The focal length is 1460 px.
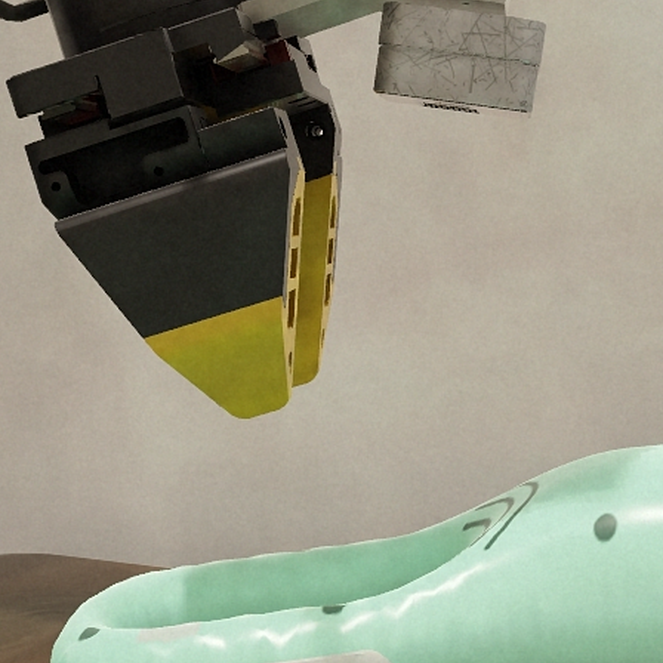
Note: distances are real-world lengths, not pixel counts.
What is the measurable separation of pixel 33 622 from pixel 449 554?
6.46 inches

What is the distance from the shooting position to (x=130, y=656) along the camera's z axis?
0.352 meters

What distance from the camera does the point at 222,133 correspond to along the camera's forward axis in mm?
355

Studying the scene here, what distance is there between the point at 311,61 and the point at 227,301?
0.100m

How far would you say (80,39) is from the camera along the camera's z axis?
385 millimetres

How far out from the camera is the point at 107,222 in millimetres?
356

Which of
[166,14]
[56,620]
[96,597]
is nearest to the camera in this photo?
[166,14]

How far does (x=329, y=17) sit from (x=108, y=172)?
3.14 inches

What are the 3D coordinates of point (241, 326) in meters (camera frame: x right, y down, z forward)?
(-0.022, -0.001, 0.356)

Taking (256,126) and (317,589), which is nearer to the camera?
(256,126)

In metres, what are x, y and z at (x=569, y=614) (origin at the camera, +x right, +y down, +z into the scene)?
(0.055, 0.066, 0.340)

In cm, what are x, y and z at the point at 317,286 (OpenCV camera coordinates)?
(-0.4, -1.3, 43.3)

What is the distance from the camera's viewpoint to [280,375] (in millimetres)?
371

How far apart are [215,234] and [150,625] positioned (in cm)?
11.5

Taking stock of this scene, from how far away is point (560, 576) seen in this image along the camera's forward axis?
0.344m

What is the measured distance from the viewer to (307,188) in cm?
43.2

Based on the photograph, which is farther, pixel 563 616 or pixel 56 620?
pixel 56 620

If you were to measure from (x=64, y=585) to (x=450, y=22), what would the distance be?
0.270 meters

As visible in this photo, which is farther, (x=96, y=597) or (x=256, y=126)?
(x=96, y=597)

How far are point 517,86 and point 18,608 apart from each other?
0.849 ft

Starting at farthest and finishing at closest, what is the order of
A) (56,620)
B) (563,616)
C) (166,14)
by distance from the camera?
(56,620) → (166,14) → (563,616)

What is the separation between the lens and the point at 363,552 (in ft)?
1.342

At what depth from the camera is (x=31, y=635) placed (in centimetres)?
47.3
